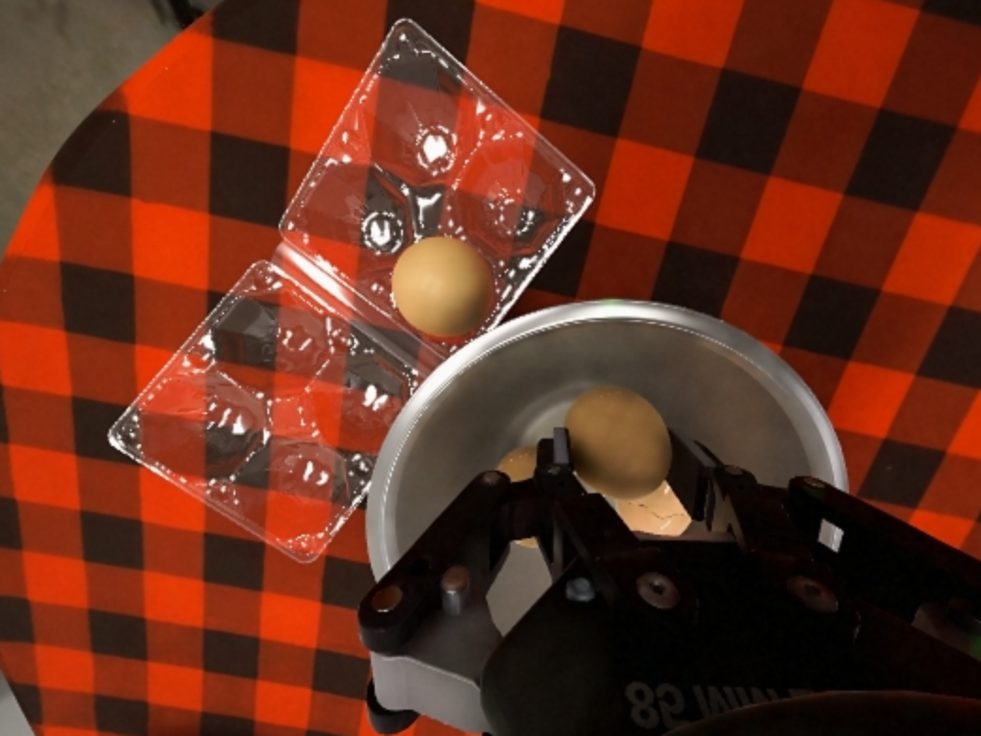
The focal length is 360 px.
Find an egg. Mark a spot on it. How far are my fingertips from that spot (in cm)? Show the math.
Where the fingertips would meet: at (614, 447), depth ~ 16.6 cm
Egg: at (622, 420), depth ~ 13.7 cm
Forward = object depth - fingertip depth = 13.7 - 16.6 = -2.9 cm
Right of the fingertips ~ -0.3 cm
Down from the fingertips ~ -1.5 cm
Distance = sqrt(forward**2 + right**2 + down**2) = sqrt((-2.9)**2 + (-0.3)**2 + (-1.5)**2) = 3.3 cm
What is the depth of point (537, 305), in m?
0.202
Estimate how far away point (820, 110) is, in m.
0.178
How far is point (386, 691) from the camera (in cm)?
6.7
